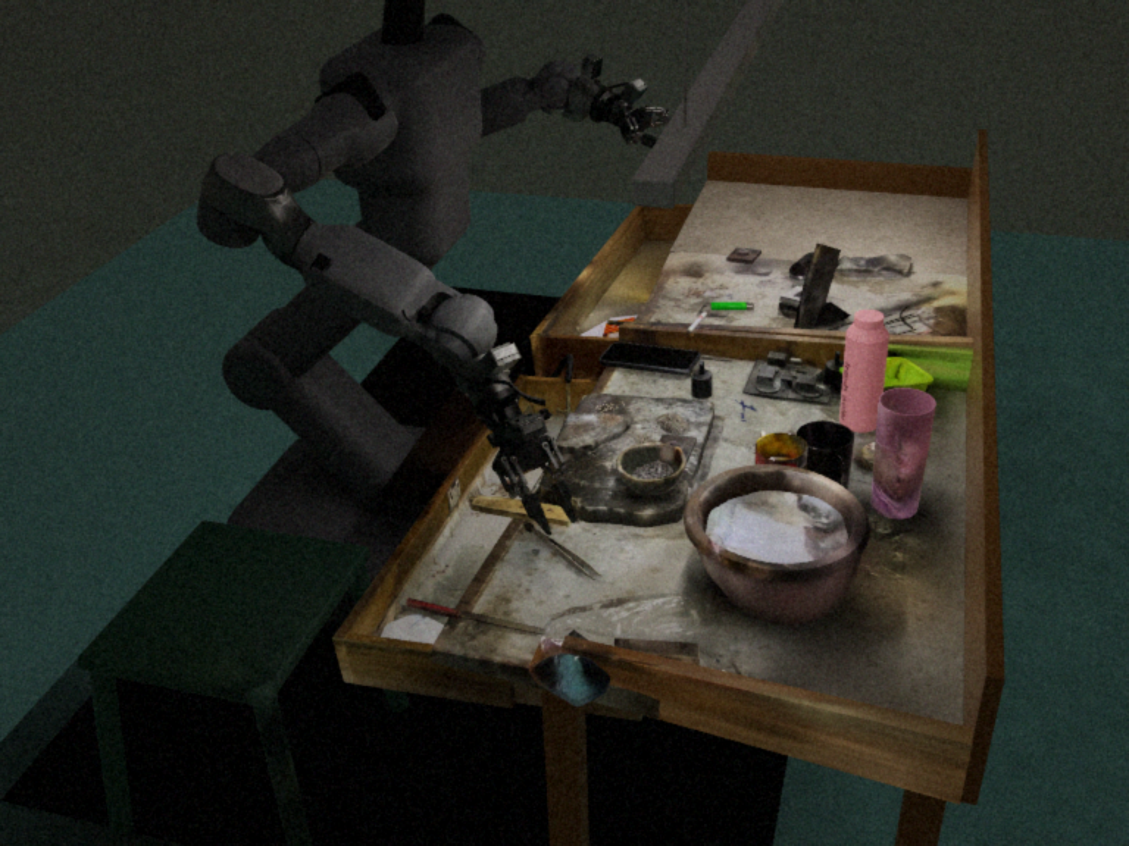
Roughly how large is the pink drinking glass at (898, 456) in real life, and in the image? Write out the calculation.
True size ≈ 18.5 cm
Edge pixels: (890, 518), (909, 387)
Apparent size = √((909 − 890)² + (518 − 387)²) = 132 px
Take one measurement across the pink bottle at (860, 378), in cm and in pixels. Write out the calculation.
True size ≈ 6.3 cm
Edge pixels: (842, 377), (884, 380)
Apparent size = √((884 − 842)² + (380 − 377)²) = 42 px
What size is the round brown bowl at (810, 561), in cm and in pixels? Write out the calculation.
True size ≈ 22.6 cm
Edge pixels: (683, 509), (858, 570)
Apparent size = √((858 − 683)² + (570 − 509)²) = 185 px
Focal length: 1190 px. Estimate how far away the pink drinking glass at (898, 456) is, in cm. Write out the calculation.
Distance = focal length × true size ÷ apparent size = 1190 × 18.5 ÷ 132 = 166.8 cm
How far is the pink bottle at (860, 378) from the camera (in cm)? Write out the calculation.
Distance = focal length × true size ÷ apparent size = 1190 × 6.3 ÷ 42 = 178.5 cm
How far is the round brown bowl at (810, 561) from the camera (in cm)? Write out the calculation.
Distance = focal length × true size ÷ apparent size = 1190 × 22.6 ÷ 185 = 145.4 cm
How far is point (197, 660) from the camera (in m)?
1.930
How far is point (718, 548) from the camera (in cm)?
143.7
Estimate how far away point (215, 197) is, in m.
1.595
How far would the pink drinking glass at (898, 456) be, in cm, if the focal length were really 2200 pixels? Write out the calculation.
Distance = focal length × true size ÷ apparent size = 2200 × 18.5 ÷ 132 = 308.3 cm
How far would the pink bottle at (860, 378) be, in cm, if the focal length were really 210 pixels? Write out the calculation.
Distance = focal length × true size ÷ apparent size = 210 × 6.3 ÷ 42 = 31.5 cm
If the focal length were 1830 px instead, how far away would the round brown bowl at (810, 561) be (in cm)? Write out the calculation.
Distance = focal length × true size ÷ apparent size = 1830 × 22.6 ÷ 185 = 223.6 cm
